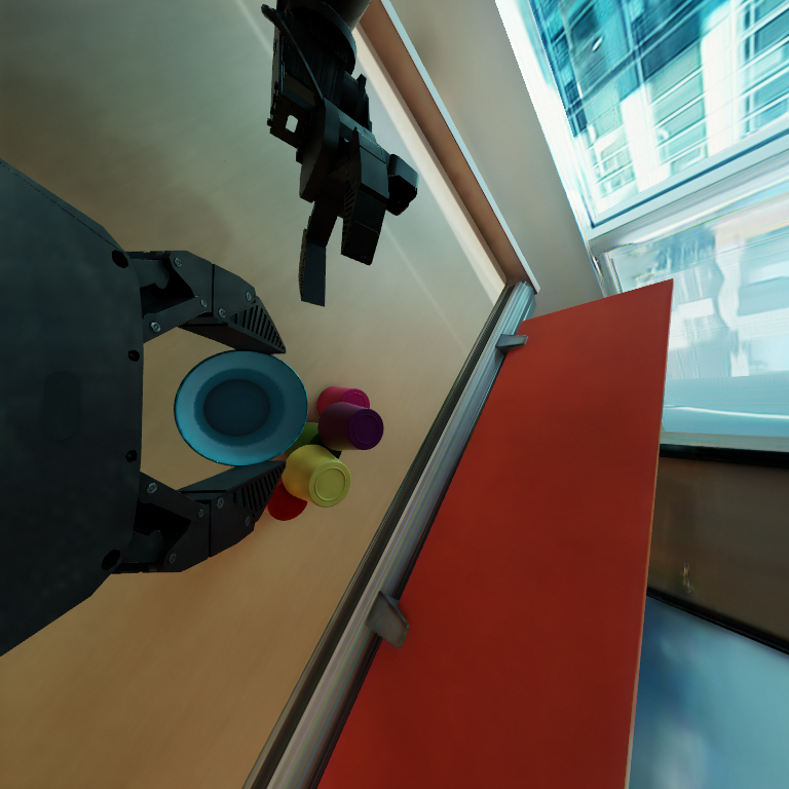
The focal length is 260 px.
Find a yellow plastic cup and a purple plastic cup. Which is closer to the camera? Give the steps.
Yellow plastic cup: pixel (314, 484), depth ≈ 29.9 cm
Purple plastic cup: pixel (337, 433), depth ≈ 34.7 cm
Depths: 29.9 < 34.7
Answer: yellow plastic cup
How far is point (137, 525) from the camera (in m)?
0.088
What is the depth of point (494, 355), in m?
0.712
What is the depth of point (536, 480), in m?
0.435
